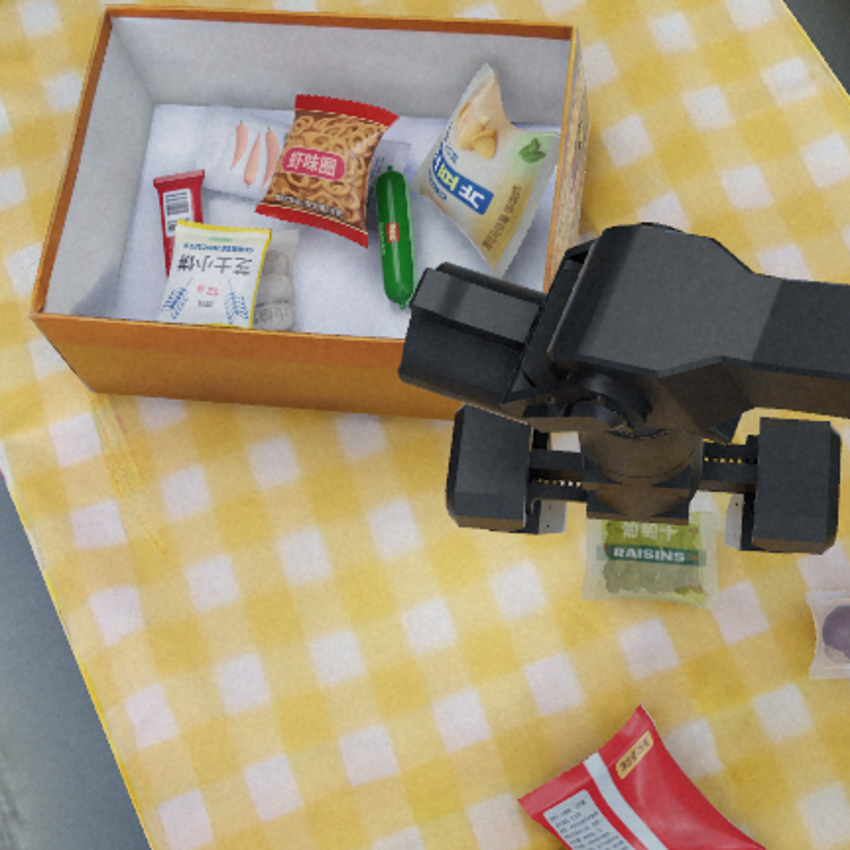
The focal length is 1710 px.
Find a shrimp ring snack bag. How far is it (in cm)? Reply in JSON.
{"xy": [335, 176], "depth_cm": 101.2}
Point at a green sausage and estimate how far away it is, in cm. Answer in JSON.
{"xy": [408, 278], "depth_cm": 102.4}
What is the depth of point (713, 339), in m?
0.629
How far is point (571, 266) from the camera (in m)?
0.722
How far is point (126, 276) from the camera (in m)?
1.068
